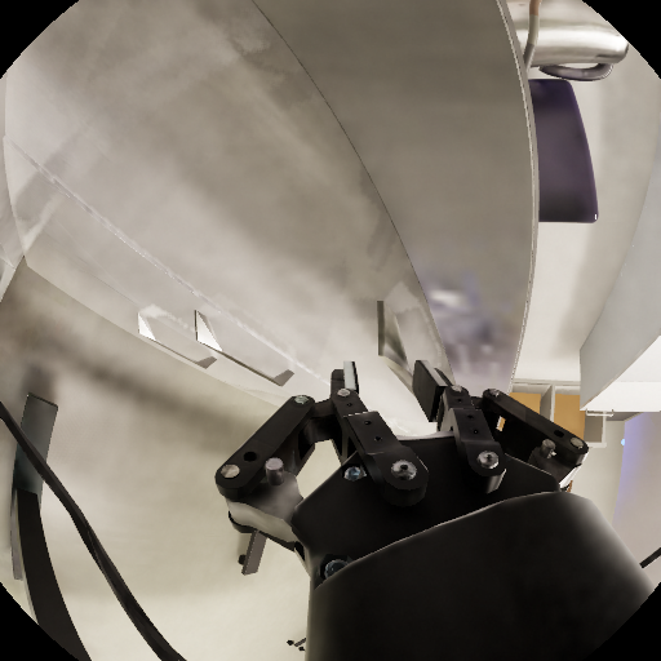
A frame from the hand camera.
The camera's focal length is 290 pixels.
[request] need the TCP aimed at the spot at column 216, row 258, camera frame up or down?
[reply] up
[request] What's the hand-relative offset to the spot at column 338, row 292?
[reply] left 0.027 metres; up 0.048 metres; forward 0.007 metres
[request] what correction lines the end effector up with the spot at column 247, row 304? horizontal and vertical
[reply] left 0.097 metres; up 0.031 metres
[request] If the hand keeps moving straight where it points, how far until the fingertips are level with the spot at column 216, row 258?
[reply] 0.016 metres
